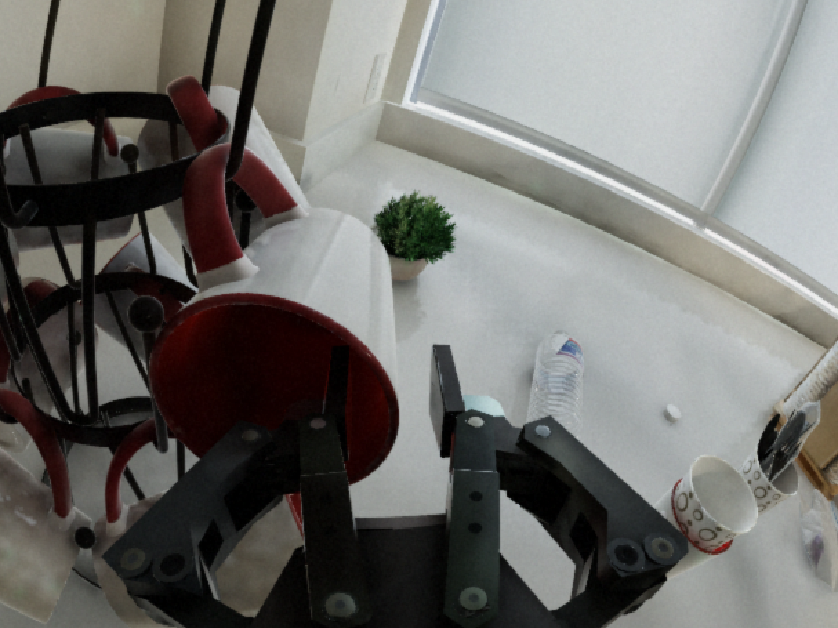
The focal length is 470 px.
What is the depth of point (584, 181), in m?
1.050
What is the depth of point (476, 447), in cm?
11.5
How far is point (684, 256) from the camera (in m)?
1.045
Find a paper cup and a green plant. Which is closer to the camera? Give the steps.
Paper cup: at (733, 511), depth ≈ 31.5 cm
Green plant: at (406, 238), depth ≈ 61.8 cm
Compare the depths: 31.5 < 61.8
Answer: paper cup
